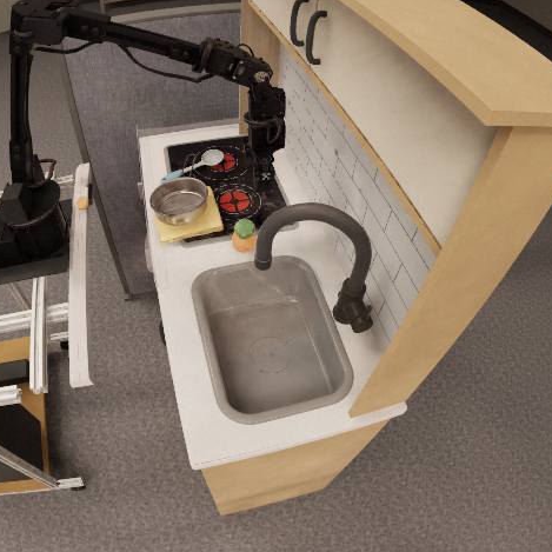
The distance from point (205,290) to the yellow cloth at (205,224) is 108 mm.
Measured from the camera, the yellow cloth at (205,224) is 676 mm away.
Of the silver metal pan at (188,191) and point (94,373), the more remote from the camera is point (94,373).
Comparing how far point (213,244) and point (378,172) are from the camera, the nearer is point (378,172).
